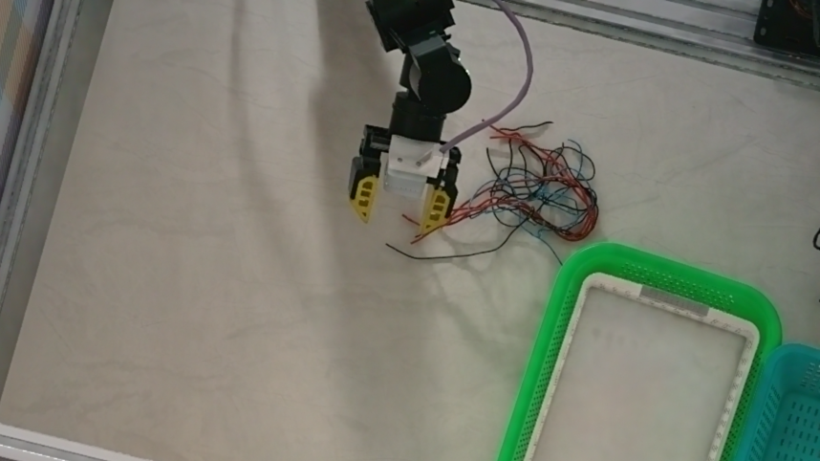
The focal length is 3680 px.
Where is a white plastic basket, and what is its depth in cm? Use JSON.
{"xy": [662, 382], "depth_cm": 422.9}
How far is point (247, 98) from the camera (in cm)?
433.0
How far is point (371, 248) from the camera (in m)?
4.30
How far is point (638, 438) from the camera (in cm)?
423.1
